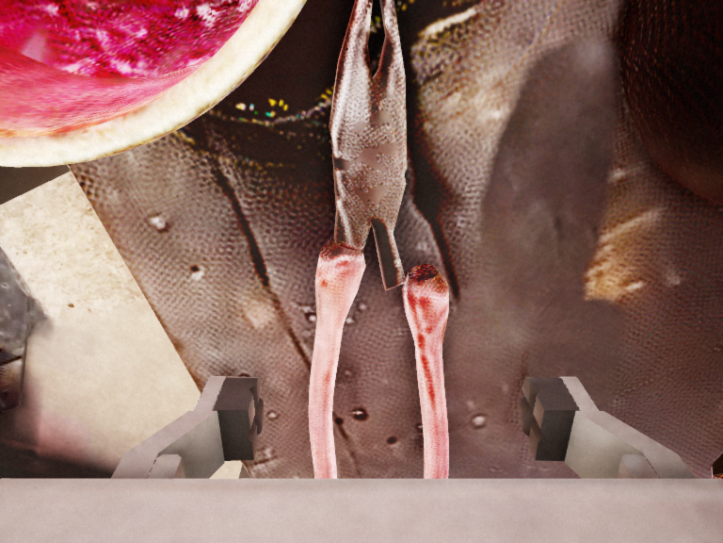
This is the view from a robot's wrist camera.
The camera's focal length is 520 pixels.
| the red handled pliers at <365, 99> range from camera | 16.5 cm |
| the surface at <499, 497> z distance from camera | 9.9 cm |
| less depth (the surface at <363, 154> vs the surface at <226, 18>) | the surface at <226, 18> |
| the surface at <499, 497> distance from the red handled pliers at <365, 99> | 12.1 cm |
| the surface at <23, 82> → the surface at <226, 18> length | 5.0 cm |
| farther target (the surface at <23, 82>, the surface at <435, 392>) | the surface at <435, 392> |
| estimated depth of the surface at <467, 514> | 9.6 cm |
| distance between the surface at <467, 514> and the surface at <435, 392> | 10.8 cm |
